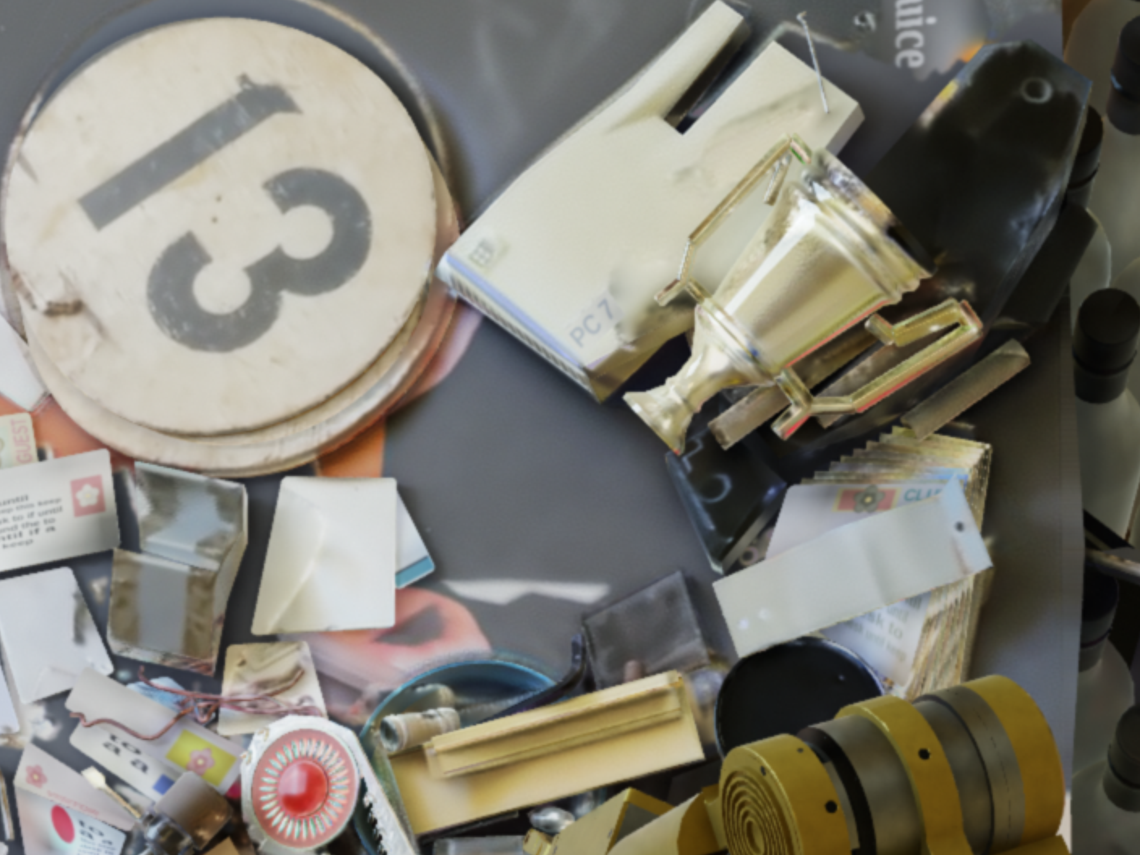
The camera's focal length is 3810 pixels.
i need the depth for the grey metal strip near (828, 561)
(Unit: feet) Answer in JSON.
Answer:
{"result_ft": 5.5}
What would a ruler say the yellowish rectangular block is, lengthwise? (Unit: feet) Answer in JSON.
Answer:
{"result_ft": 0.4}
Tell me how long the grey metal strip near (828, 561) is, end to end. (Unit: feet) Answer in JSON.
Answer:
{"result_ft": 0.4}
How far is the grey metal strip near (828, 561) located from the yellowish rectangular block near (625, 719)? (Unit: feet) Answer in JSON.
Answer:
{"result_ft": 0.4}
